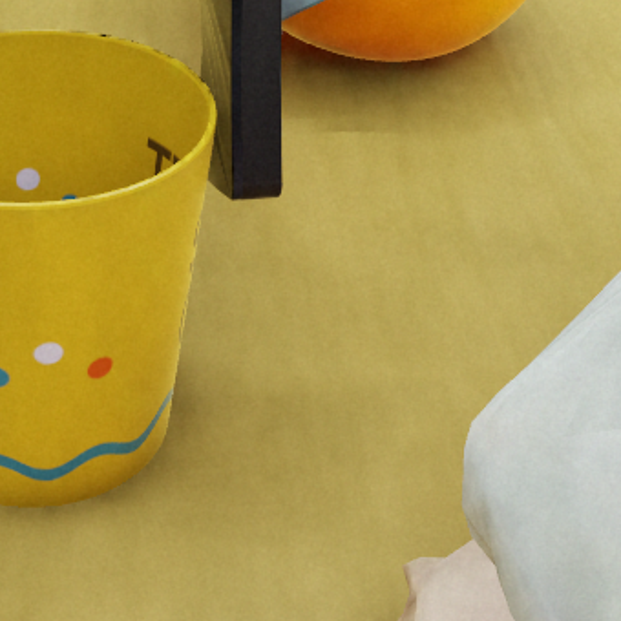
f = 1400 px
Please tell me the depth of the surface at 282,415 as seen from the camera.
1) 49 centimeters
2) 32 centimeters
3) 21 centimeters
3)

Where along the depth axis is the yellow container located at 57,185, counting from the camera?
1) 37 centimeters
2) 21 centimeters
2)

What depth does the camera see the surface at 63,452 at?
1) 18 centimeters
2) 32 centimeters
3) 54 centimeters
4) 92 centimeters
1)

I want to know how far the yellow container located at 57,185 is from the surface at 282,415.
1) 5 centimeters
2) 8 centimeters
1)

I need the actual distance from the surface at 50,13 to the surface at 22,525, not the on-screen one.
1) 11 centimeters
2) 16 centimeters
2)

